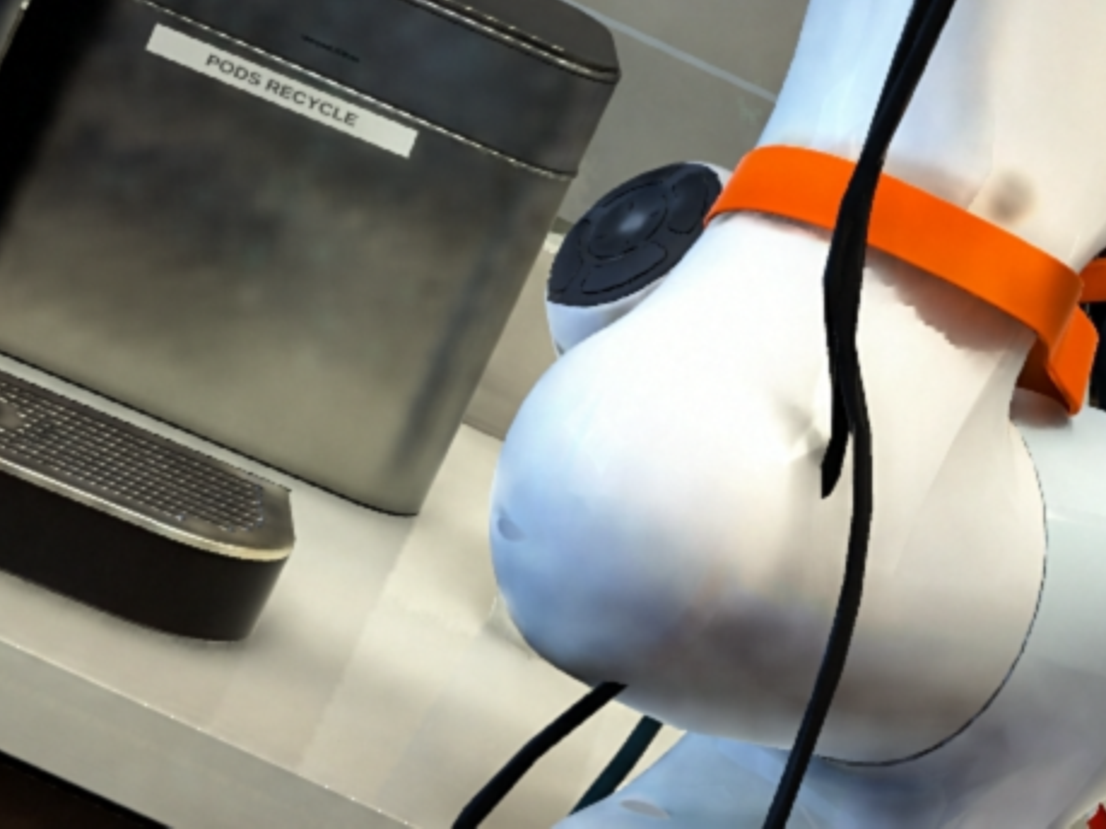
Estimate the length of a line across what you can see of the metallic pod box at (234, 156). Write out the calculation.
Real size ≈ 24.2 cm
Edge pixels: (5, 55), (524, 285)
Size in the image = √((524 − 5)² + (285 − 55)²) = 568 px
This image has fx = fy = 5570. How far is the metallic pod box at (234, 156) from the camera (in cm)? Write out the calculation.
Depth = focal length × real size ÷ size in the image = 5570 × 24.2 ÷ 568 = 237.3 cm
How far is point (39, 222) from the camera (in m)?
2.360
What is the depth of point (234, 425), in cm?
238.6
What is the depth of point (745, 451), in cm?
140.7
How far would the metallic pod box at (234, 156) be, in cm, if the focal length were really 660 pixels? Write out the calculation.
Depth = focal length × real size ÷ size in the image = 660 × 24.2 ÷ 568 = 28.1 cm
